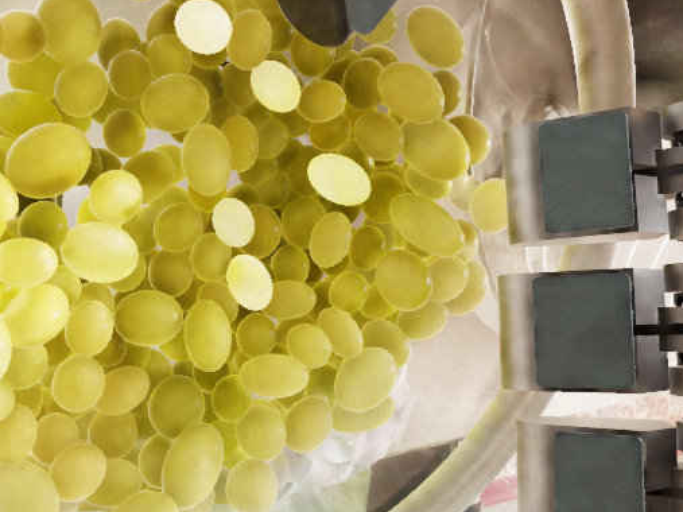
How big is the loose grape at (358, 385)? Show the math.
Real size ≈ 2.6 cm
Edge pixels: (340, 404), (390, 354)
Size in pixels = √((390 - 340)² + (404 - 354)²) = 71 px
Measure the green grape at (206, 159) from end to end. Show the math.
Real size ≈ 2.3 cm
Edge pixels: (206, 123), (206, 195)
Size in pixels = 195 - 123 = 72 px
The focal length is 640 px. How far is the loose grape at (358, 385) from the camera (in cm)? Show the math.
Distance from the camera = focal length × real size / size in pixels = 640 × 2.6 / 71 = 23.4 cm
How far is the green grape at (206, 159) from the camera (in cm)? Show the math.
Distance from the camera = focal length × real size / size in pixels = 640 × 2.3 / 72 = 20.4 cm
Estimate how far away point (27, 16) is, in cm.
16.1
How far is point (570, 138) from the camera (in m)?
0.12
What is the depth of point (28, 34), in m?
0.16
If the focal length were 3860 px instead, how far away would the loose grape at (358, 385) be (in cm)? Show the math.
Distance from the camera = focal length × real size / size in pixels = 3860 × 2.6 / 71 = 141.4 cm
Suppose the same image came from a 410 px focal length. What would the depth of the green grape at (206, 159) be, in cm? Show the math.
Distance from the camera = focal length × real size / size in pixels = 410 × 2.3 / 72 = 13.1 cm
